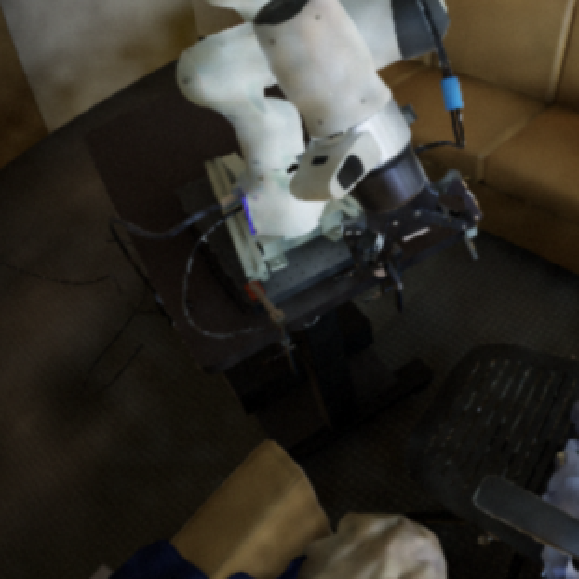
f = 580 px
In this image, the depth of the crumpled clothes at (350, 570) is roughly eighty-four centimetres.
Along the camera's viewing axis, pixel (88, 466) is one hundred seventy-eight centimetres out.
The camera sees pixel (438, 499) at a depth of ninety-eight centimetres.
